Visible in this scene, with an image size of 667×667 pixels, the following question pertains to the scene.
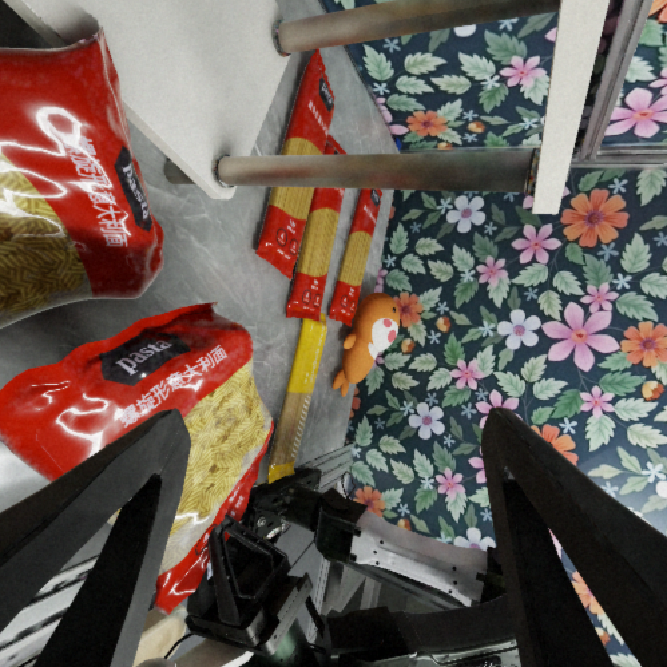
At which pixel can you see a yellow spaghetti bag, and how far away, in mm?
(305, 364), 630 mm

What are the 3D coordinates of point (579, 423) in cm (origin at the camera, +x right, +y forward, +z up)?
(51.5, 70.7, -19.0)

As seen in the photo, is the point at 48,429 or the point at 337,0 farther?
the point at 337,0

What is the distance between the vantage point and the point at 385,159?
0.873 feet

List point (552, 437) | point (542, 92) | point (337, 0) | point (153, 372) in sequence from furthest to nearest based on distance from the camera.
point (552, 437), point (542, 92), point (337, 0), point (153, 372)

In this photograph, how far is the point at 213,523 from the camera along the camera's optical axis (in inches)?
11.56

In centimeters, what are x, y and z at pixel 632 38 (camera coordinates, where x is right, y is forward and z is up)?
(38.5, 46.0, 37.4)

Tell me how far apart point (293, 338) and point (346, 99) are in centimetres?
41.2

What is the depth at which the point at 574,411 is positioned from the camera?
71.4cm

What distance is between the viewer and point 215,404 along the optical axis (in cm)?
28.7

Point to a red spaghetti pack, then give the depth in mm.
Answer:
(314, 84), 522 mm

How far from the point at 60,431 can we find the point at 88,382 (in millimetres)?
27

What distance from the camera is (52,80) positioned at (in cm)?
22.5

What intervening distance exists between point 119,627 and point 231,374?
225mm

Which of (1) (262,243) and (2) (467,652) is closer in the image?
(2) (467,652)

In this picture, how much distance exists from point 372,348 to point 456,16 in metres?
0.541

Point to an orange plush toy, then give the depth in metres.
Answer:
(377, 321), 0.746 metres

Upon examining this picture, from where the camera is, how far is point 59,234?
0.872 ft

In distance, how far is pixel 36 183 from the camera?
245 mm

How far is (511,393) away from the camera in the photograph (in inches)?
30.66
